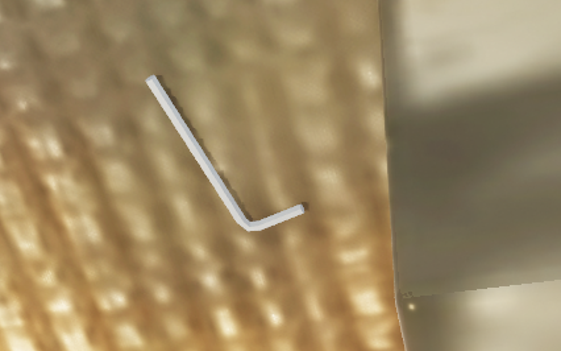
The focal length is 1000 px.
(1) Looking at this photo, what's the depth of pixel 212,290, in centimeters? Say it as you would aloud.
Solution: Thirty-one centimetres.
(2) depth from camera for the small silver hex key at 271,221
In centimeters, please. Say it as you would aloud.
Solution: Thirty centimetres.
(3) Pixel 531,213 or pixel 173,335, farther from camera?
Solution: Pixel 173,335.
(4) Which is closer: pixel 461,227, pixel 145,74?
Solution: Pixel 461,227.
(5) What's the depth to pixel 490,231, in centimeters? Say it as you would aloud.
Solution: Thirteen centimetres.
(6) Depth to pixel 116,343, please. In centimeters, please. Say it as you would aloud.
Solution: Thirty-three centimetres.
